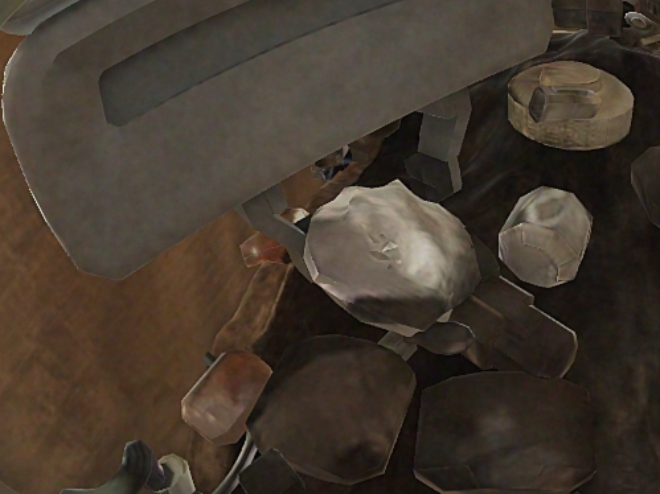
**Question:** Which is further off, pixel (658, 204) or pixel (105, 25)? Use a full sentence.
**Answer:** Of pixel (658, 204) and pixel (105, 25), the more distant from the viewpoint is pixel (658, 204).

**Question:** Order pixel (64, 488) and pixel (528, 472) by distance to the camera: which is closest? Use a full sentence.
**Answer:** Pixel (64, 488) and pixel (528, 472) differ in depth, and the closer of them is pixel (528, 472).

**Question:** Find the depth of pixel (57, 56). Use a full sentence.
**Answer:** From the viewpoint of this photo, pixel (57, 56) is 9 cm away.

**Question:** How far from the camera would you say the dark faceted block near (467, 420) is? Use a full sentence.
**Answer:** The distance from the camera to the dark faceted block near (467, 420) is 13 cm.

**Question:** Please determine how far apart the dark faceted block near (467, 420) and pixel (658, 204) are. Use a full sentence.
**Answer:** The distance from the dark faceted block near (467, 420) to pixel (658, 204) is 11 cm.

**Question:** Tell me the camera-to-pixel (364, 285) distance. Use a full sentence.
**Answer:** From where the picture was taken, pixel (364, 285) is about 14 cm away.

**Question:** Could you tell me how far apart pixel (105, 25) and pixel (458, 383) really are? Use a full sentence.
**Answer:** Between pixel (105, 25) and pixel (458, 383), the distance is 14 cm.

